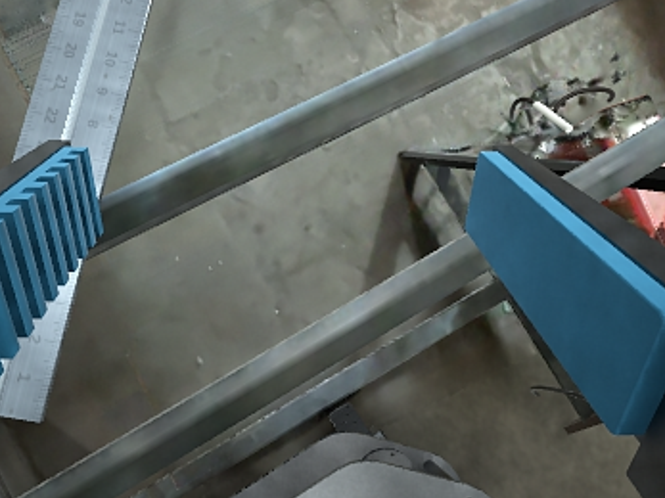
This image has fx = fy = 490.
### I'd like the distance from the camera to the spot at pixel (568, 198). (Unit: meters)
0.069 m

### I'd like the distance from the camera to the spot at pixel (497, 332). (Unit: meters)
1.066 m

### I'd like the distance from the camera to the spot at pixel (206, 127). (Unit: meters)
1.030 m

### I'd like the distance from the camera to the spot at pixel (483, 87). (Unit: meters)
1.132 m

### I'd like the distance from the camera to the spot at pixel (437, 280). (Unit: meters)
0.150 m

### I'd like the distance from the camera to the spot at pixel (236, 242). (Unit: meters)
1.010 m

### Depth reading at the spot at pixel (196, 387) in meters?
0.965 m

